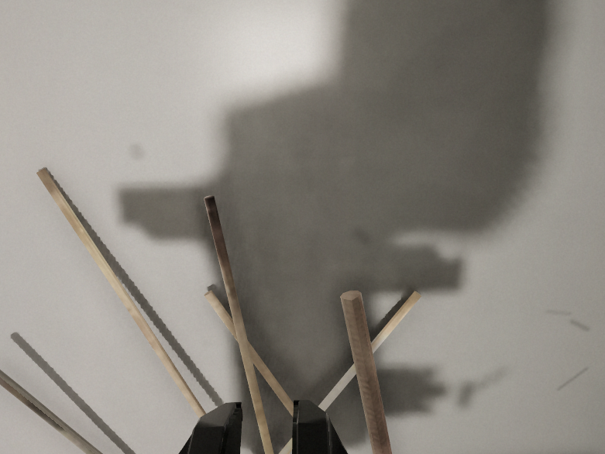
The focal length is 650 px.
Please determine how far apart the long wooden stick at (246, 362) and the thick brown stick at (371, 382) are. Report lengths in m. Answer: About 0.045 m, straight-line.
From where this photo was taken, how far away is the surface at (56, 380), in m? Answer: Approximately 0.243 m.
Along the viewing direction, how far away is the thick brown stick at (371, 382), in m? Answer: Depth: 0.229 m.
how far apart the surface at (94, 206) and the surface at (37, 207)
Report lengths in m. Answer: Best guess: 0.019 m.
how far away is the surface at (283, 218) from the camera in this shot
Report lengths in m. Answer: The camera is 0.219 m from the surface at (283, 218).
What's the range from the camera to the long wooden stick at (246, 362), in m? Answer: It's roughly 0.230 m from the lens.
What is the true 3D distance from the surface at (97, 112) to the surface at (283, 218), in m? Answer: I get 0.069 m.
